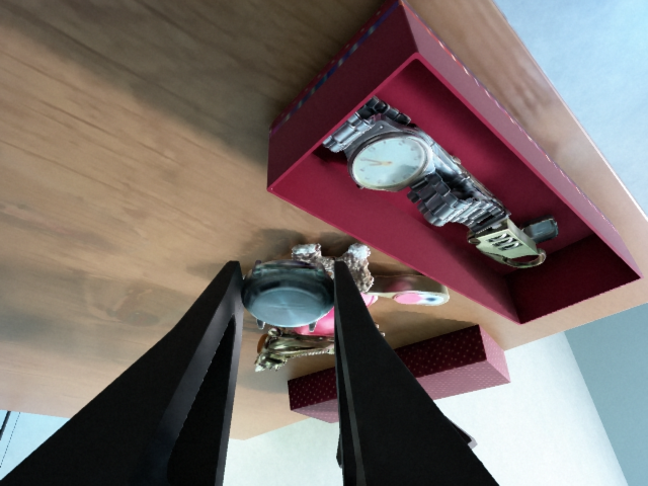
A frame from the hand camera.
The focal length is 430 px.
Input: how about the point at (393, 352), is it farther than 0.055 m from the camera
Output: Yes
Input: Guess how far the silver watch @ (414, 153) is from the lens.
Output: 0.162 m
Input: More than 3.3 m between the camera and the point at (558, 411)?
Output: No
Input: The point at (333, 52) or the point at (491, 446), farther from camera?
Output: The point at (491, 446)
Input: Guess how far the point at (151, 444) is from the lens.
Output: 0.066 m
Input: Find the distance between the point at (474, 285) and the camera.
Output: 0.221 m
Input: Give the depth of the point at (267, 375) relative to the camera.
Output: 0.382 m
